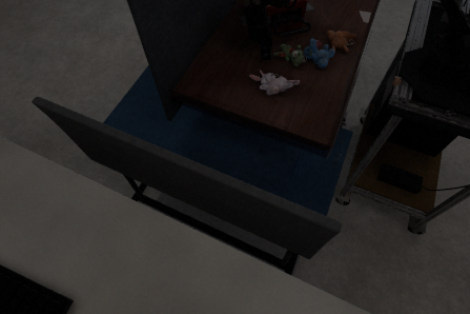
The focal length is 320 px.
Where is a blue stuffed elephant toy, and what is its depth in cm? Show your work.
Position in the image: (324, 57)
Opposite edges: (308, 45), (329, 59)
Size in the image = sqrt((329 - 308)^2 + (59 - 45)^2) = 25 px
True size ≈ 6.4 cm
Depth = focal length * true size / size in the image = 320 * 6.4 / 25 = 81.9 cm
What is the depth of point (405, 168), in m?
1.20
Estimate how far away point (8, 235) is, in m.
0.56
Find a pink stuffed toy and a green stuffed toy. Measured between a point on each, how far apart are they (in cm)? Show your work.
Pink stuffed toy: at (272, 84), depth ≈ 77.1 cm
Green stuffed toy: at (295, 60), depth ≈ 81.2 cm
Offset across the image ≈ 9.3 cm
Depth offset = 81.2 - 77.1 = 4.1 cm
Total distance = sqrt(offset across the image^2 + depth offset^2) = sqrt(9.3^2 + 4.1^2) = 10.2 cm
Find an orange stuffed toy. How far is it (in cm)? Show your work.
Position in the image: (341, 38)
Opposite edges: (330, 40), (355, 42)
Size in the image = sqrt((355 - 330)^2 + (42 - 40)^2) = 25 px
True size ≈ 6.3 cm
Depth = focal length * true size / size in the image = 320 * 6.3 / 25 = 80.6 cm
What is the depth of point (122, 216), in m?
0.57
